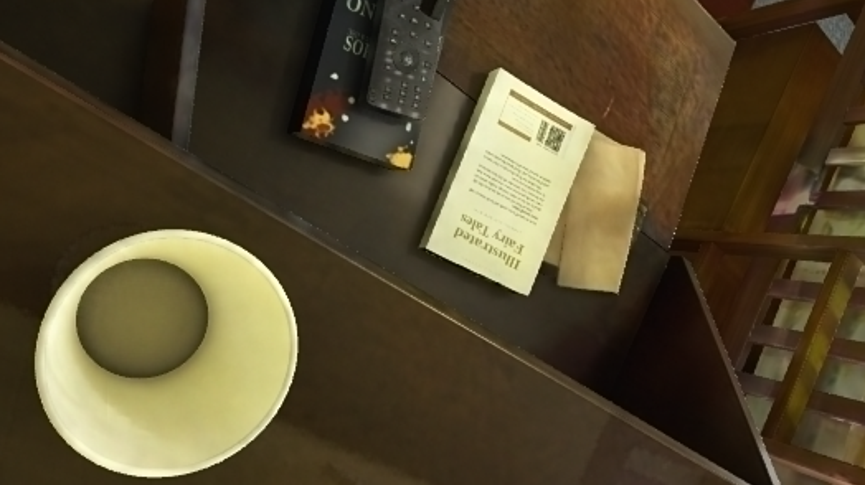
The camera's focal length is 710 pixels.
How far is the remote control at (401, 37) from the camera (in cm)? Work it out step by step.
Physical span ≈ 6.2 cm
Opposite edges: (371, 32), (438, 44)
Span in the image = sqrt((438 - 371)^2 + (44 - 32)^2) = 68 px
Distance = focal length * physical span / span in the image = 710 * 6.2 / 68 = 64.7 cm
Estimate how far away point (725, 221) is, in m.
1.612
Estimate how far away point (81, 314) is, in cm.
33.4
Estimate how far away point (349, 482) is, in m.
0.414
